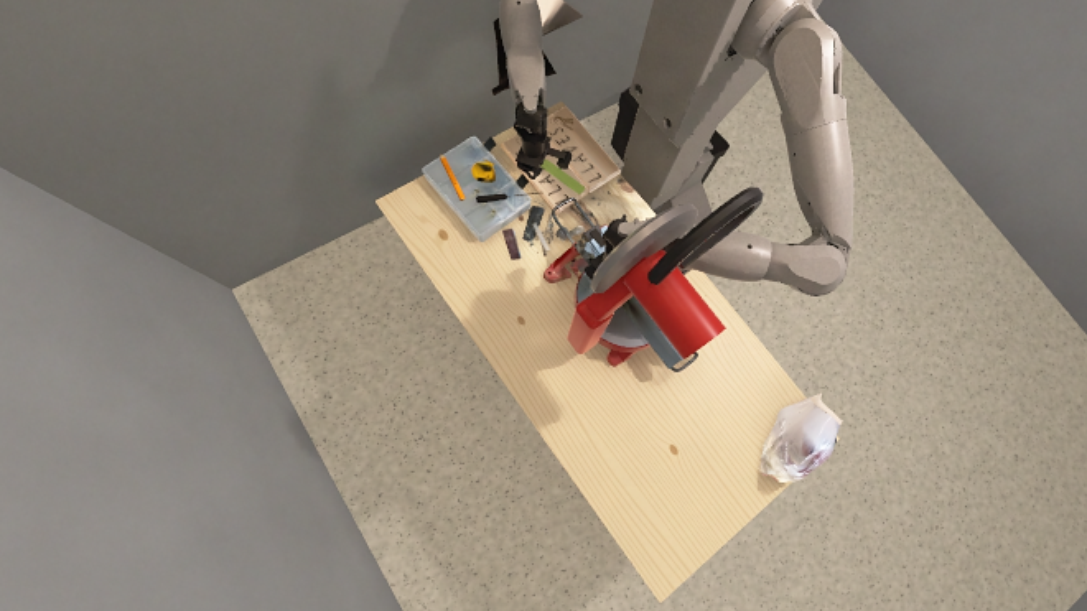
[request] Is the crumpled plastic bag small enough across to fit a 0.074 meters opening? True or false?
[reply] false
